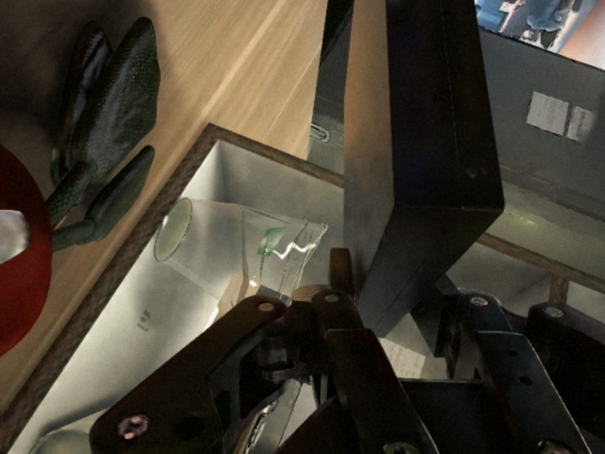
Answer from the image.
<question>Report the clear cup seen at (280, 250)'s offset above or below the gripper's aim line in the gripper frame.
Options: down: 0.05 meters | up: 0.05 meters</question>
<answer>down: 0.05 meters</answer>
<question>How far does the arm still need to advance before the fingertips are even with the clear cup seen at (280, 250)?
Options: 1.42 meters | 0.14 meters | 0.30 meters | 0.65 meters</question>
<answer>0.14 meters</answer>
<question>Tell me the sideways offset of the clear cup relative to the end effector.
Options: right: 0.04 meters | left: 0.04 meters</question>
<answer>left: 0.04 meters</answer>
